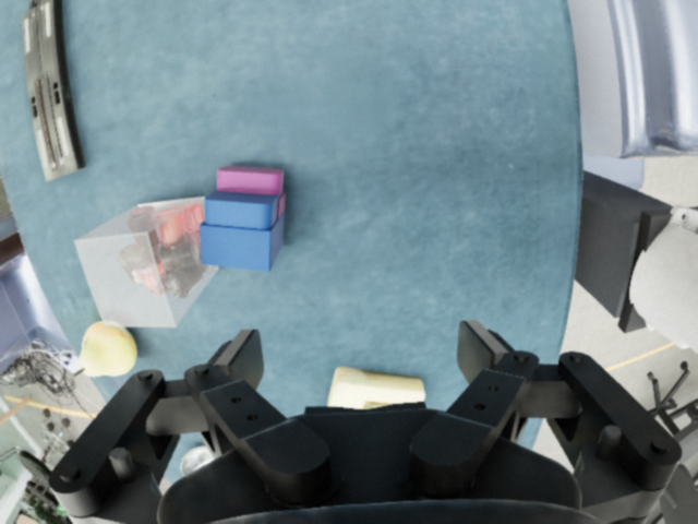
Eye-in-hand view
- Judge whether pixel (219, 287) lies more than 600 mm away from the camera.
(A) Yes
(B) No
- B
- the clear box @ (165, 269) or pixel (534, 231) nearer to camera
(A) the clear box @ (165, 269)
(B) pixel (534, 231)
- A
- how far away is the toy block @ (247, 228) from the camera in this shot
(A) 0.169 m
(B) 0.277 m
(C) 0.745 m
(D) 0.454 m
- B
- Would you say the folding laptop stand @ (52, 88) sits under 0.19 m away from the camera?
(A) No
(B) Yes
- A
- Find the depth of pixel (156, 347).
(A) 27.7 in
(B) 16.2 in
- B
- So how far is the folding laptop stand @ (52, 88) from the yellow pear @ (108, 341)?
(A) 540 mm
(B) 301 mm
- B
